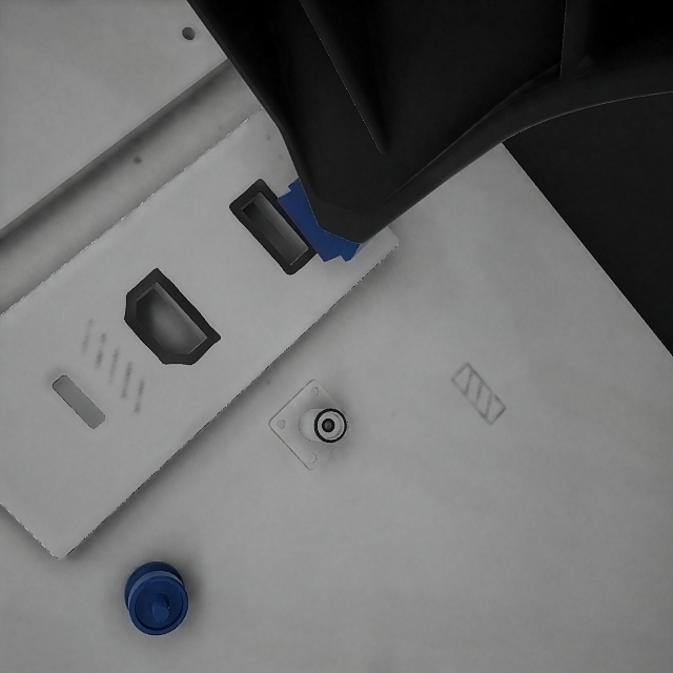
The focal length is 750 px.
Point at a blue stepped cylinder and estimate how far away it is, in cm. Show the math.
Location: (154, 603)
Endpoints: (127, 608), (184, 588)
Span in pixels = √((184 - 127)² + (608 - 588)²) = 60 px
Actual span ≈ 1.3 cm
Distance from the camera = focal length × actual span / span in pixels = 750 × 1.3 / 60 = 16.2 cm
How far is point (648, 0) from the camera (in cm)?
8.2
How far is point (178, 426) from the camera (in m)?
0.180
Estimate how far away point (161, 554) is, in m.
0.184
